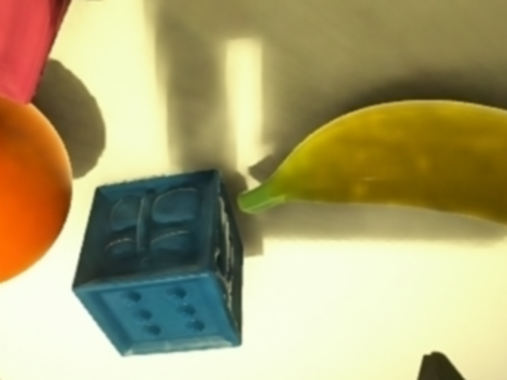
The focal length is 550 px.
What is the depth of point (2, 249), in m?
0.167
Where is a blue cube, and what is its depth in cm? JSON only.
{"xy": [171, 231], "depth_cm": 21.1}
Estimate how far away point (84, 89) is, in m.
0.196
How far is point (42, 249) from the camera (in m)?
0.182
